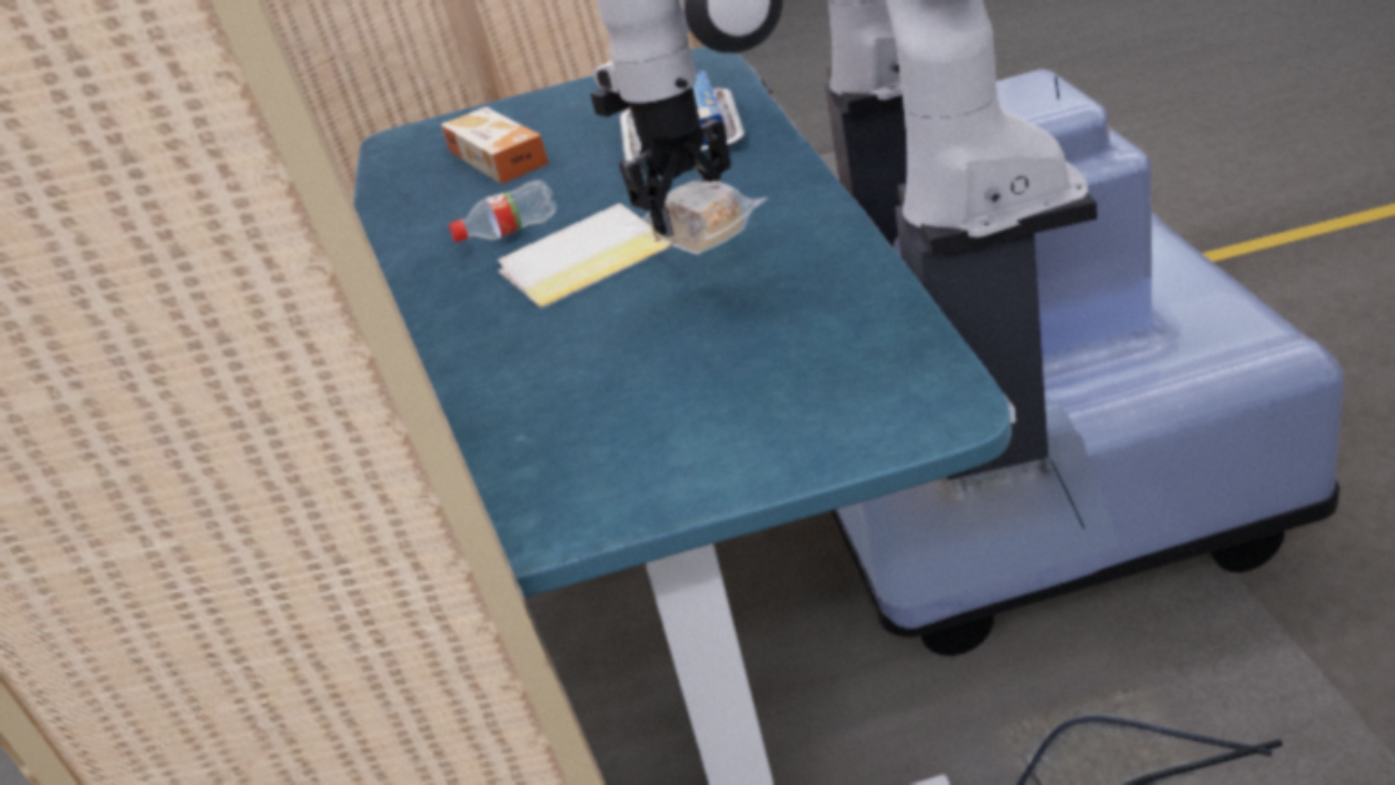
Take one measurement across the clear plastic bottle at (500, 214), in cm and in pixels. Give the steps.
Real size: about 12.7 cm
Edges: (465, 228), (549, 197)
Apparent size = sqrt((549 - 465)^2 + (228 - 197)^2) = 90 px
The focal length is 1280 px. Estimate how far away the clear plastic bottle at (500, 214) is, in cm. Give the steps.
Distance from the camera = focal length * real size / apparent size = 1280 * 12.7 / 90 = 180.6 cm
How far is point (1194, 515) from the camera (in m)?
1.867
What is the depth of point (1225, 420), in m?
1.789
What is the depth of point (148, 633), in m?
1.128
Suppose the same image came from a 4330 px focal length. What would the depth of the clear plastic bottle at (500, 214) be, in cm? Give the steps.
Distance from the camera = focal length * real size / apparent size = 4330 * 12.7 / 90 = 611.0 cm
